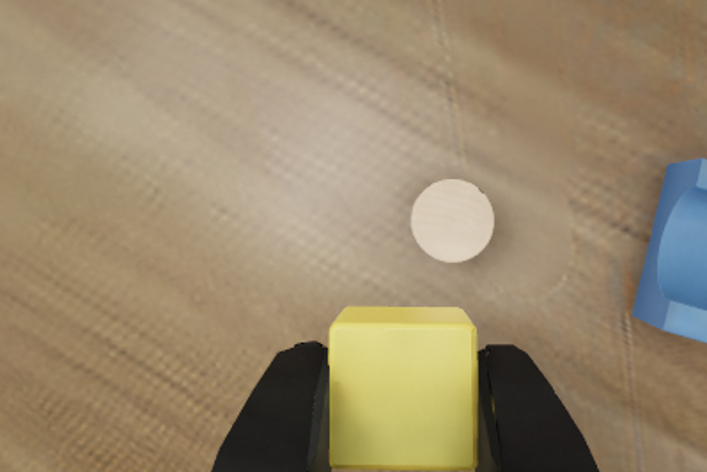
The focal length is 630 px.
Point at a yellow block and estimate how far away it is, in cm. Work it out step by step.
Location: (427, 364)
Edges: (402, 307), (402, 470)
Span in the image = 470 - 307 = 163 px
True span: about 3.3 cm
Depth = focal length * true span / span in the image = 630 * 3.3 / 163 = 12.8 cm
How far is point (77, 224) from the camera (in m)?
0.247
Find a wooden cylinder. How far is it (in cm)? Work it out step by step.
Location: (443, 224)
Edges: (423, 190), (482, 250)
Span in the image = sqrt((482 - 423)^2 + (250 - 190)^2) = 84 px
True span: about 2.8 cm
Depth = focal length * true span / span in the image = 630 * 2.8 / 84 = 21.0 cm
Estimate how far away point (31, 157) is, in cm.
25.0
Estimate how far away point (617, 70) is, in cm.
25.2
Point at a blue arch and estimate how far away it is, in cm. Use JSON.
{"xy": [670, 283], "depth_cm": 22.7}
